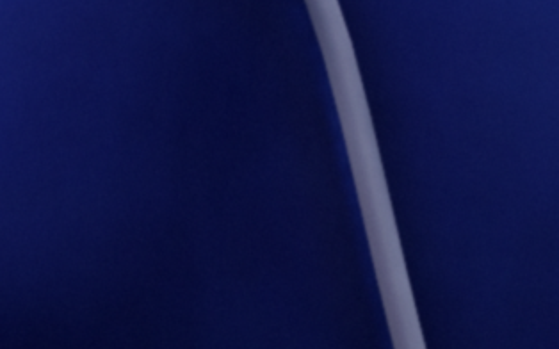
Of the spot at pixel x=244, y=109 and the spot at pixel x=463, y=120, which one is farther from the camera? Answer in JSON. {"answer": "spot at pixel x=463, y=120"}
Judge whether the spot at pixel x=399, y=198 lies more than 20 centimetres away from the camera. Answer in JSON. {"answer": false}
Would you say the spot at pixel x=403, y=246 is behind the spot at pixel x=321, y=173, depth-wise, from the camera's view? Answer in JSON. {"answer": true}
